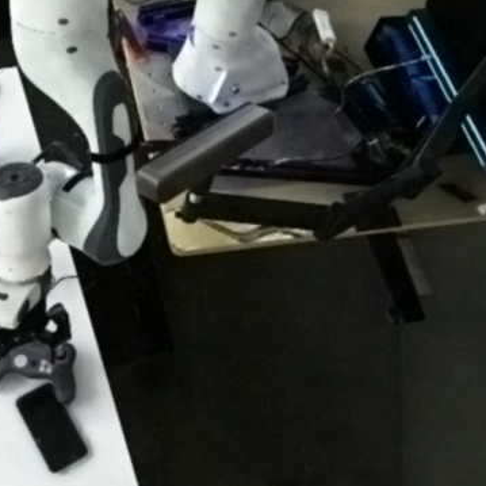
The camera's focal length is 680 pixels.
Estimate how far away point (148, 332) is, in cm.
178.2
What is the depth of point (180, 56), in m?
1.251
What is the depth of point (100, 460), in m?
1.084
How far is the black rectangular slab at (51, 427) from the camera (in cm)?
109.6
